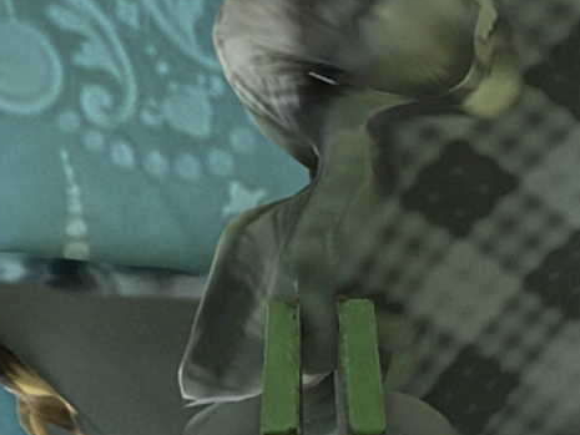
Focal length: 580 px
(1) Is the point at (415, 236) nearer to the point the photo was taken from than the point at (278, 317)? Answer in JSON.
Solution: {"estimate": false}
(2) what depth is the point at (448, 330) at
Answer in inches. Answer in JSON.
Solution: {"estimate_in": 6.0}
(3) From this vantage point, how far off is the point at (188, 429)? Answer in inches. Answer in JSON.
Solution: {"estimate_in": 6.9}
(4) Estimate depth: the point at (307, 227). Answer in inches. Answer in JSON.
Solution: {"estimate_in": 5.6}
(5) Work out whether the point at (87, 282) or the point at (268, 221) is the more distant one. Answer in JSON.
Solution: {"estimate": "point at (87, 282)"}
